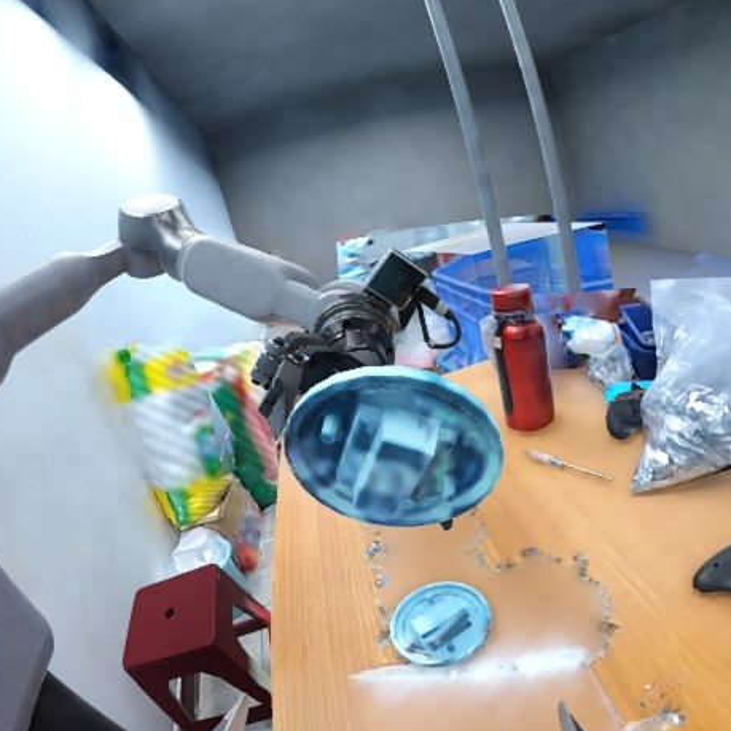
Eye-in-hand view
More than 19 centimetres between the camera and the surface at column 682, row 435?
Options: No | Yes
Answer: Yes
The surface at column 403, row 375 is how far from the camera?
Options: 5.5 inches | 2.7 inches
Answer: 5.5 inches
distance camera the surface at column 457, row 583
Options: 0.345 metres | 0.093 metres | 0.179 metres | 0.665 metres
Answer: 0.345 metres
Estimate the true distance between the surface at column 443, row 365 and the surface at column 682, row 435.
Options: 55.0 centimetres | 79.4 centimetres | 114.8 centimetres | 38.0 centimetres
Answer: 114.8 centimetres
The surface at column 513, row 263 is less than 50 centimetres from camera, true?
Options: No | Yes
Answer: No
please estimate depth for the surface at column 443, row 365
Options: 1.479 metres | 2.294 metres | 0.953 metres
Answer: 1.479 metres
